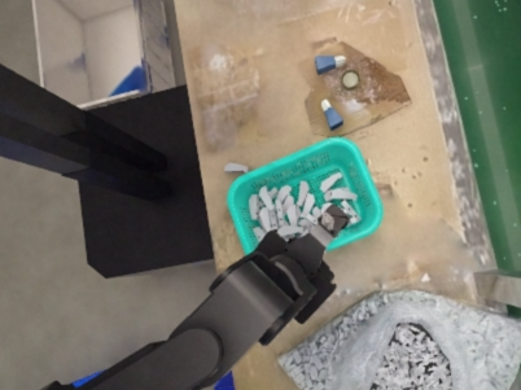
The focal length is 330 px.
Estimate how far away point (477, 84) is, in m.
0.534
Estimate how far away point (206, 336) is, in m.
0.266
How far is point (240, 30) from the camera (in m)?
0.590
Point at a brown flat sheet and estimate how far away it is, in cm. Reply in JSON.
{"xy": [371, 100], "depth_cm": 54.4}
